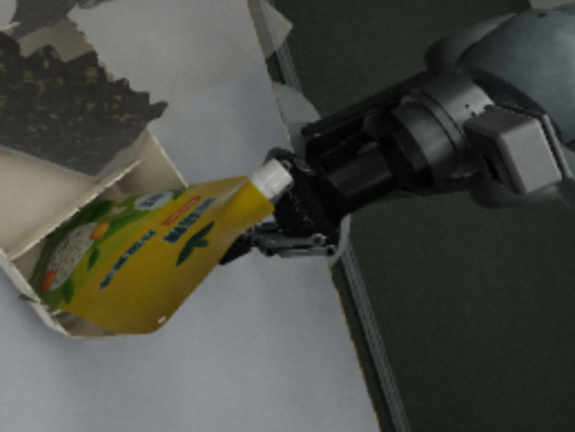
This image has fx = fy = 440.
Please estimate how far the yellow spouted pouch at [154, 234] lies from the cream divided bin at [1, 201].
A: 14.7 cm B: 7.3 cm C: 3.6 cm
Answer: A: 14.7 cm
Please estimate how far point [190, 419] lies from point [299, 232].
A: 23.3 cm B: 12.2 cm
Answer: A: 23.3 cm
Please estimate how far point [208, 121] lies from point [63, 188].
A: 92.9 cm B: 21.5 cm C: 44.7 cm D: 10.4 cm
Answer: B: 21.5 cm
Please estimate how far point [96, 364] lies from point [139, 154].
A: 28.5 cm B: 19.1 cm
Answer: B: 19.1 cm
